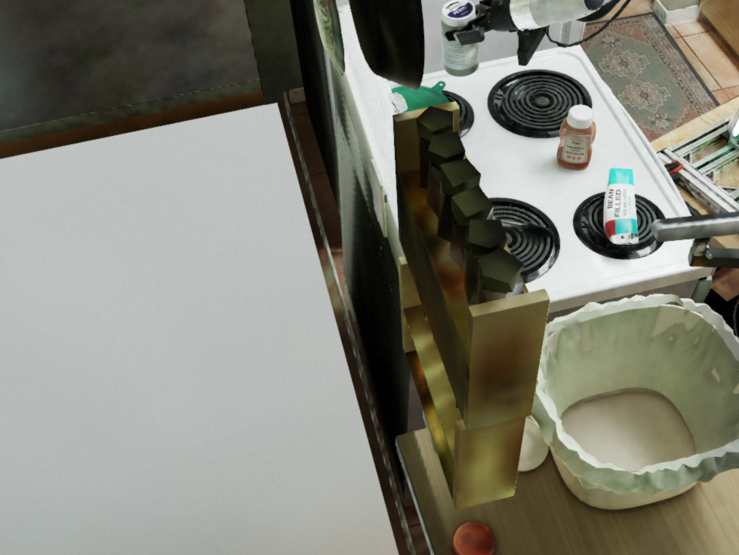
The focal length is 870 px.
**Question:** camera to the surface at <126, 121> distance pls
Use centimetres. A rough figure will do. Return JSON.
**Answer:** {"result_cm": 348}

**Question:** What depth does the camera see the ketchup bottle @ <576, 149> at? Use centimetres. A rough figure will do. Return JSON.
**Answer:** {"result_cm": 190}

**Question:** Camera distance of the decorative plate @ <323, 13>? Use centimetres. A rough figure will do. Return JSON.
**Answer:** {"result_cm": 151}

